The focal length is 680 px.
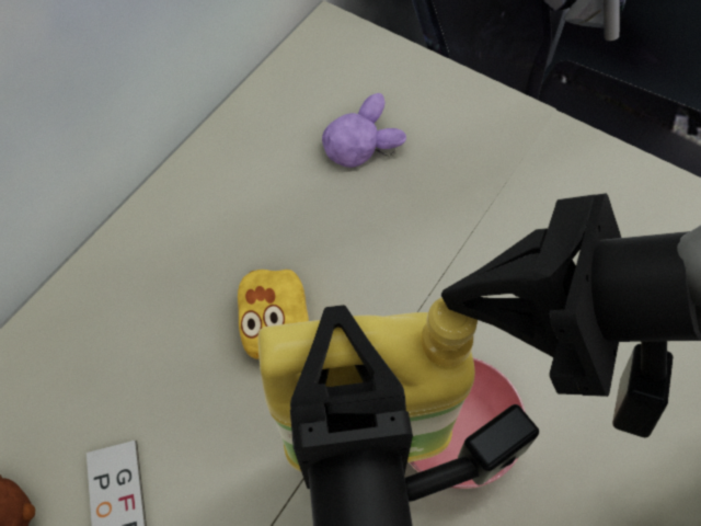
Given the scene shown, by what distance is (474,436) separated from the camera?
393mm

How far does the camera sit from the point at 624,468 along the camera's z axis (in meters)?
0.697

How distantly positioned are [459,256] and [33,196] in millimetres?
486

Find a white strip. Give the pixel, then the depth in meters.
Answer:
(112, 488), 0.690 meters

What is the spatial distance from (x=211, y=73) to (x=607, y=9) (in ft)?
2.662

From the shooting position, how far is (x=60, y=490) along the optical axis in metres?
0.694

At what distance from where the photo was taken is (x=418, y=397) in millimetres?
468

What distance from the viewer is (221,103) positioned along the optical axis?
94.0 cm

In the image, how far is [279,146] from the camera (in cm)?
89.9

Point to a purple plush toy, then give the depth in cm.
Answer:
(344,145), 84.9 cm

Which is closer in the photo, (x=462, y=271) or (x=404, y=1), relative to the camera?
(x=462, y=271)

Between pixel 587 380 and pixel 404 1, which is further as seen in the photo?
pixel 404 1

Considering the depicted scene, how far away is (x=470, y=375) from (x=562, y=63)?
109.0 centimetres

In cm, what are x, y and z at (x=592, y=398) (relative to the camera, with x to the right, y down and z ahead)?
(26.2, 14.7, 73.2)

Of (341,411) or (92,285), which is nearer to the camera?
(341,411)

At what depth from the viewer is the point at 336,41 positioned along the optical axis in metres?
0.989

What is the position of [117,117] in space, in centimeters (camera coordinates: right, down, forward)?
(-26.8, -16.7, 77.9)

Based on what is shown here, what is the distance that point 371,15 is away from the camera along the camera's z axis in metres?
1.214

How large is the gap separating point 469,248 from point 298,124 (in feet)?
0.952
